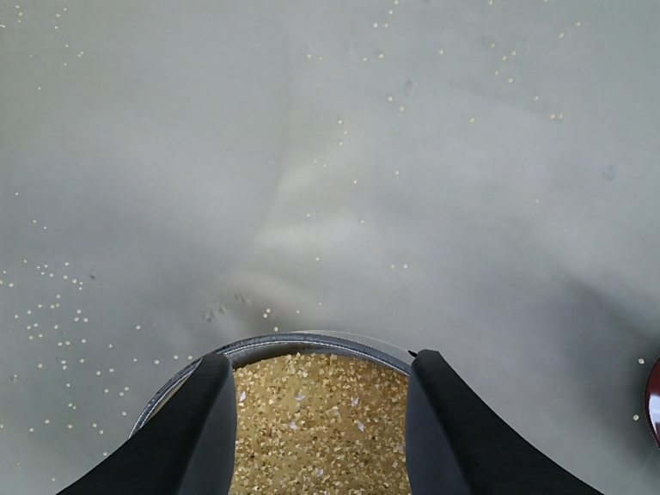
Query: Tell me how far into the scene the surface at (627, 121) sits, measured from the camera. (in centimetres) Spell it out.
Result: Twenty centimetres
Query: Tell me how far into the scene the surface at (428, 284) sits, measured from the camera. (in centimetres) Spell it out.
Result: Twenty-three centimetres
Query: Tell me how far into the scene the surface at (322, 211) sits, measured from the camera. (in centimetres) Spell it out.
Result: Twenty-four centimetres
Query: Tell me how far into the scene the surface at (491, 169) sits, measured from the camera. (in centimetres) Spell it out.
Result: Twenty-two centimetres
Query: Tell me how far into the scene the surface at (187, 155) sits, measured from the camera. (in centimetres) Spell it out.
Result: Twenty-six centimetres
